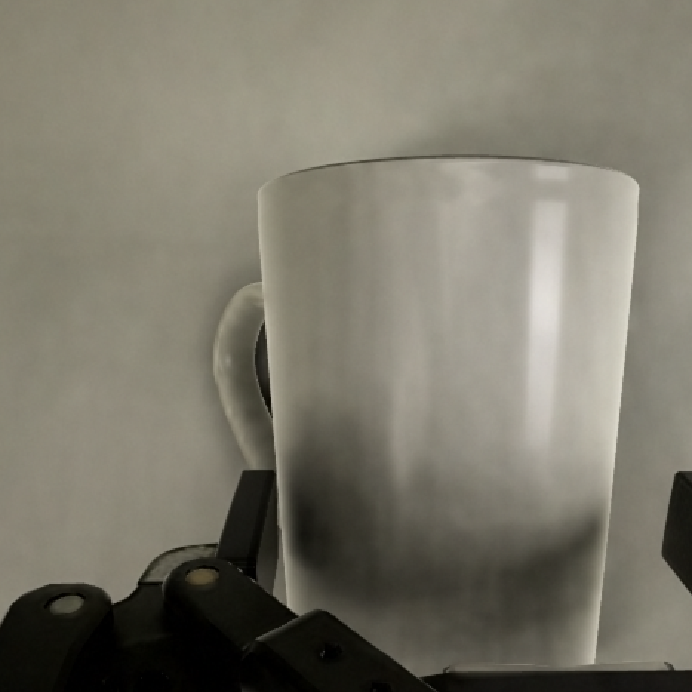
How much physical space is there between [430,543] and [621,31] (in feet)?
0.495

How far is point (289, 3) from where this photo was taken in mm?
226

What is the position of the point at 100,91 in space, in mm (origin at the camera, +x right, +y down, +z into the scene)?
(-80, -83, 244)

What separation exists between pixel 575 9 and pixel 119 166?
14.7 centimetres

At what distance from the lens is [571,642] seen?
0.143 meters

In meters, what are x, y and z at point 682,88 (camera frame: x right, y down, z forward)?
(0.090, -0.069, 0.194)

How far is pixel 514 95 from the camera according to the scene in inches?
8.13

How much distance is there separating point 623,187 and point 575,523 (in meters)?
0.066

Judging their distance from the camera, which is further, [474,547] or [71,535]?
[71,535]

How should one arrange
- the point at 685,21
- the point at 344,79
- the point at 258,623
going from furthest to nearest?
the point at 344,79 > the point at 685,21 > the point at 258,623

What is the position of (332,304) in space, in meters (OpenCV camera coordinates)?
(-0.002, -0.008, 0.136)

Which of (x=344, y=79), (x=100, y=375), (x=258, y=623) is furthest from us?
(x=100, y=375)

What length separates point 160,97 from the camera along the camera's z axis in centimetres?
23.8

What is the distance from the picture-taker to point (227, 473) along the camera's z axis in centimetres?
22.8

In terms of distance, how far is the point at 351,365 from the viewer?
0.444 feet

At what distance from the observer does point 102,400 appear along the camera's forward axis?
0.790 ft

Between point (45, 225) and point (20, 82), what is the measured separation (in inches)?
1.96

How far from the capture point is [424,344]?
5.10 inches

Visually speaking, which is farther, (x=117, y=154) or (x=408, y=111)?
(x=117, y=154)

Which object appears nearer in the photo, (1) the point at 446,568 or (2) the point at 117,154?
(1) the point at 446,568

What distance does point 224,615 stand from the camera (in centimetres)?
10.0

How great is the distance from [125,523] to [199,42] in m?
0.156

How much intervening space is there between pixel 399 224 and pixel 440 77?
0.102 meters
